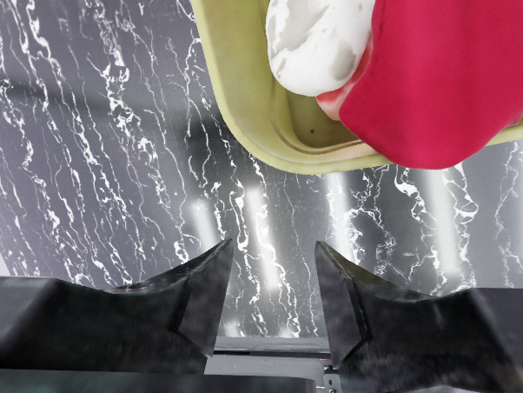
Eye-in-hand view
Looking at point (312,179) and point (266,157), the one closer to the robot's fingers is point (266,157).
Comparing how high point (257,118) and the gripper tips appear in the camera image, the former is higher.
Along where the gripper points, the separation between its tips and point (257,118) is 12 cm.
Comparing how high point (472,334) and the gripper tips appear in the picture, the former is lower.
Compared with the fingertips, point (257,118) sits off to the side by 2 cm left.
